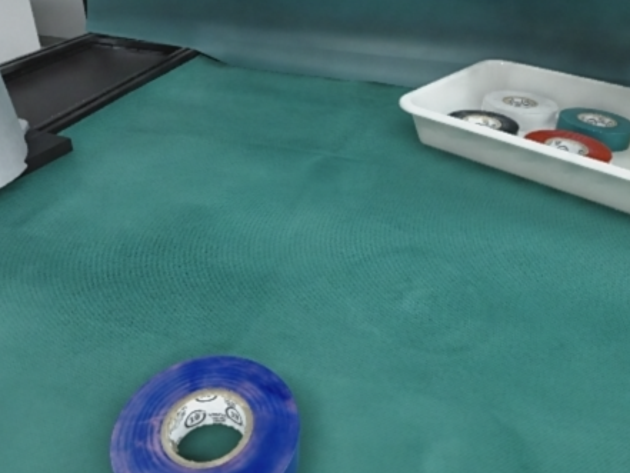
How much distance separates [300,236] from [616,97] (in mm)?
398

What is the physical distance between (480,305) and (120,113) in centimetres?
40.5

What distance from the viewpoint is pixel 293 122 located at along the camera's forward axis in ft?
1.773

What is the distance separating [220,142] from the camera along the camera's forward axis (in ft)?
1.622

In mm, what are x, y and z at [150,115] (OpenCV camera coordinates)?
(-172, -128, 544)

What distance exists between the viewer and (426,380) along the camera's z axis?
0.270 m

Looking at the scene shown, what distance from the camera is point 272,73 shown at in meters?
0.673

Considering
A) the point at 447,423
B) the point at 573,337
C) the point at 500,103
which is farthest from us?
the point at 500,103

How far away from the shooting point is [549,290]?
1.080 ft

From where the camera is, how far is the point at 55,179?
42.7 cm

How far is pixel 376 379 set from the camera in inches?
10.61

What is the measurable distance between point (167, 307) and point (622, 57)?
57.8 cm

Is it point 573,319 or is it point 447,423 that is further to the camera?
point 573,319

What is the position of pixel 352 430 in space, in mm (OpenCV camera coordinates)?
(17, 87, 245)

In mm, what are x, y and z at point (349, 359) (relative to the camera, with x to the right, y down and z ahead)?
(18, 63, 280)

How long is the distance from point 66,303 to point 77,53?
54.1 cm

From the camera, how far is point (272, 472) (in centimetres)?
20.7

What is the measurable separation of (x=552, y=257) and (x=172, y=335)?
0.252 m

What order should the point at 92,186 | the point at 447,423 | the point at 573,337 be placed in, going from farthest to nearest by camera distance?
the point at 92,186, the point at 573,337, the point at 447,423

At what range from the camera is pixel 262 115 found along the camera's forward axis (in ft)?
1.817

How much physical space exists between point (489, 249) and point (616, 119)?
10.62 inches
